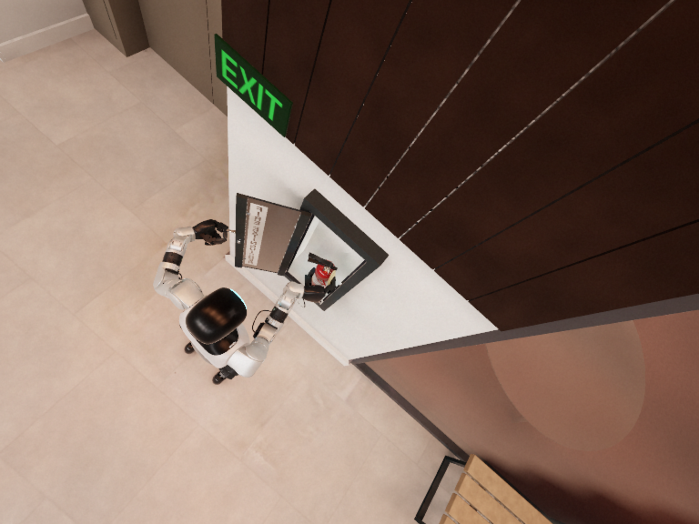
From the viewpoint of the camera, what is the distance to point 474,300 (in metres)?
0.868

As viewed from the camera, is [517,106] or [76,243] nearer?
[517,106]

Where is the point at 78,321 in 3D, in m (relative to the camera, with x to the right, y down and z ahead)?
(-1.466, 0.323, 1.799)

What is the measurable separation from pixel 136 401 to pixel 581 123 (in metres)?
2.162

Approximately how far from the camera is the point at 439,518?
2049 mm

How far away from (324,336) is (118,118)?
200.6 cm

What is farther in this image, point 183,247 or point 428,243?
point 183,247

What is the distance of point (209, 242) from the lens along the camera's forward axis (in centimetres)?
123.7

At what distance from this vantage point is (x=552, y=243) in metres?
0.608

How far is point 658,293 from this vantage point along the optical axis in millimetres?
552

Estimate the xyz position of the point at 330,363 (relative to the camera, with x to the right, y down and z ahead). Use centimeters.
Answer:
(-12.1, 65.7, 215.0)

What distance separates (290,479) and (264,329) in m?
1.216

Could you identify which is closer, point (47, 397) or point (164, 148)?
point (47, 397)

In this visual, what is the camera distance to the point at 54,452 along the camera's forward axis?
5.242 feet

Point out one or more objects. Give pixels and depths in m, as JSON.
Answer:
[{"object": "extinguisher cabinet door", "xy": [254, 246], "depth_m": 1.263}]

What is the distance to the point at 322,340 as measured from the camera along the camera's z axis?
2.080m

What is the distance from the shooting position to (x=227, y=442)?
72.09 inches

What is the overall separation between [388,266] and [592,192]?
1.951 ft
